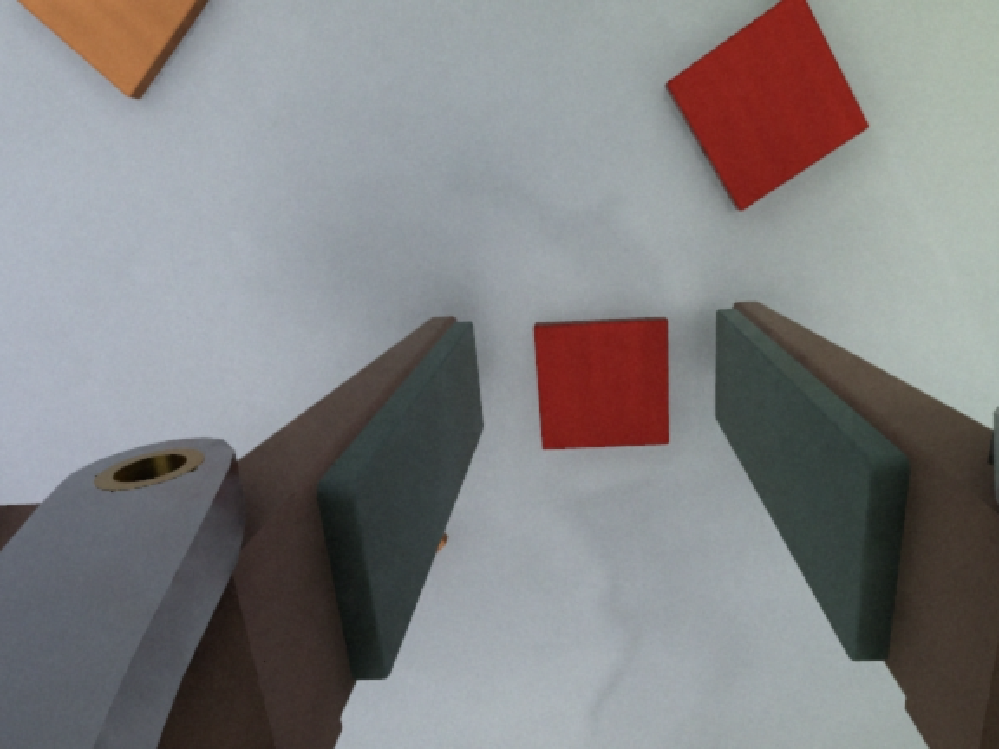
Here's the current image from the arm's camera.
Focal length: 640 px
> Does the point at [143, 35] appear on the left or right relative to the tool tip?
left
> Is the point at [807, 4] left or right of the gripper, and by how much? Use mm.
right 35 millimeters
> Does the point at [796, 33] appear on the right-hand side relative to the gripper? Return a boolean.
true
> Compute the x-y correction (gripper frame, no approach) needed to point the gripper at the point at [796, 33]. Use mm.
right 33 millimeters and up 54 millimeters
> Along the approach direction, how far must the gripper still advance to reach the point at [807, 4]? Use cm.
about 1.4 centimeters
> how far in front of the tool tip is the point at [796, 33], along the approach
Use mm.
about 14 millimeters
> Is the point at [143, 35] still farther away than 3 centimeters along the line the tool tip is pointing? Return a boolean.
false
